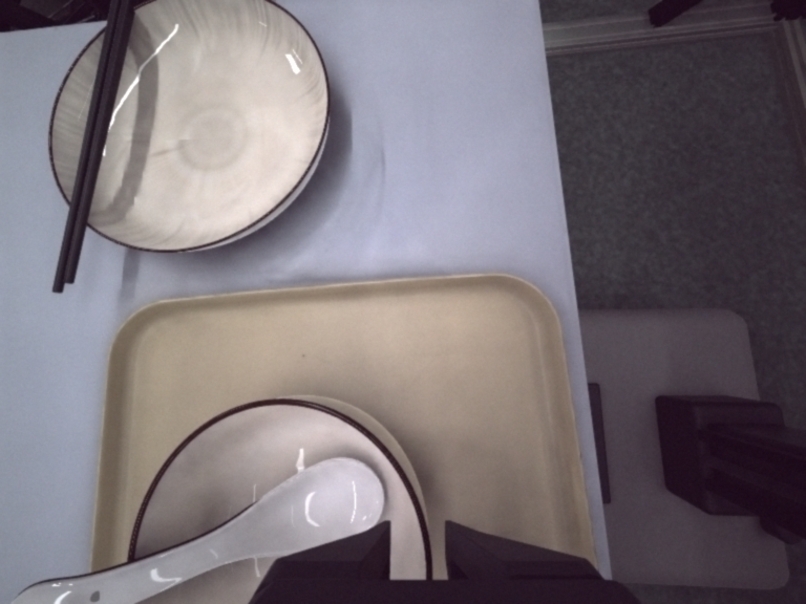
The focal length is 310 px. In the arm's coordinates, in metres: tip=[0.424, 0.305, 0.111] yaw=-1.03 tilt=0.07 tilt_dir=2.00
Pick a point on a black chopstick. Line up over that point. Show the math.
Black chopstick: pixel (90, 177)
Going straight down, the gripper lands at: (418, 522)
Error right in the picture ≈ -0.193 m
Error up in the picture ≈ 0.178 m
Picture right, in the arm's axes = (cos(yaw), sin(yaw)) = (cos(-1.03), sin(-1.03)) = (0.515, -0.857)
Picture up, in the arm's axes = (-sin(yaw), cos(yaw)) = (0.857, 0.515)
Move = error right × picture right + error up × picture up = -0.193 × (0.515, -0.857) + 0.178 × (0.857, 0.515) = (0.053, 0.257) m
Goal = tip + move = (0.424, 0.305) + (0.053, 0.257) = (0.477, 0.562) m
Length of the move = √(0.053² + 0.257²) = 0.262 m
Lined up before the move (within 0.02 m)? 0.262 ≥ 0.02, so no
